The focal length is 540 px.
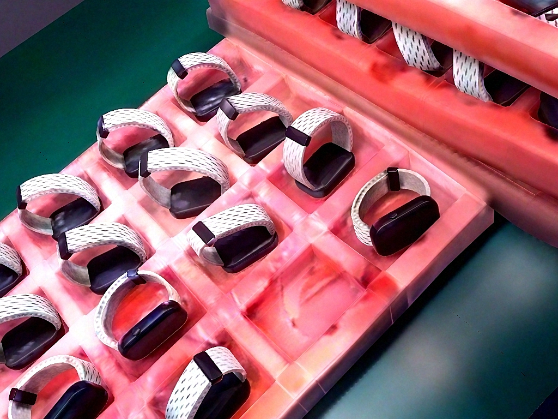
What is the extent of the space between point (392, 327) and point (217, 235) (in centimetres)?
14.6

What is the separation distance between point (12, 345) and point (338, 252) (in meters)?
0.277

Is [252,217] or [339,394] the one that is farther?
[252,217]

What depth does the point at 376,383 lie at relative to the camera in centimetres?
38.1

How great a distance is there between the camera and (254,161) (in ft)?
1.604

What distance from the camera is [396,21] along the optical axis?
1.183 feet

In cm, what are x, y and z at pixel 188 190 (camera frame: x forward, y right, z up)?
(48.3, -8.0, 1.7)

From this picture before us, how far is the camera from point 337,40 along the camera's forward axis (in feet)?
1.404

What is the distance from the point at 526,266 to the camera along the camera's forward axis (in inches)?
15.63

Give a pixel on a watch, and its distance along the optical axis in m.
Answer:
(249,228), 0.450 m

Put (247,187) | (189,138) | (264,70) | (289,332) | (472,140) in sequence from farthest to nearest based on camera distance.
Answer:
(264,70) → (189,138) → (247,187) → (289,332) → (472,140)

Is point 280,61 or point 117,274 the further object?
point 280,61

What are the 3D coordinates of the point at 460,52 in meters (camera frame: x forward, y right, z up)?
(0.349, 0.116, 0.101)

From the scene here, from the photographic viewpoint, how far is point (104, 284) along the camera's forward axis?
1.484ft

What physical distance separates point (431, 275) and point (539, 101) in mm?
139

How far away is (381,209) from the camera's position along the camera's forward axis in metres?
0.438

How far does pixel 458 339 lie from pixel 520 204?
10.2cm

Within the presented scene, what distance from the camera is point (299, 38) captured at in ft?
1.483
